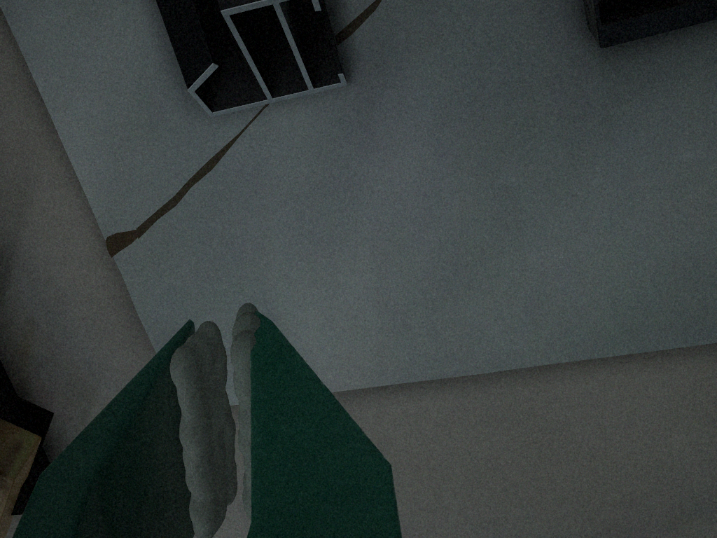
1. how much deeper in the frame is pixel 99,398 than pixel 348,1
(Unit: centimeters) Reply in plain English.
By about 8.6 cm.
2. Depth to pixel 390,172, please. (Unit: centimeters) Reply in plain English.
19.0 cm.
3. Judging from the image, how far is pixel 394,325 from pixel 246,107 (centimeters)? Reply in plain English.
Approximately 7.0 cm.
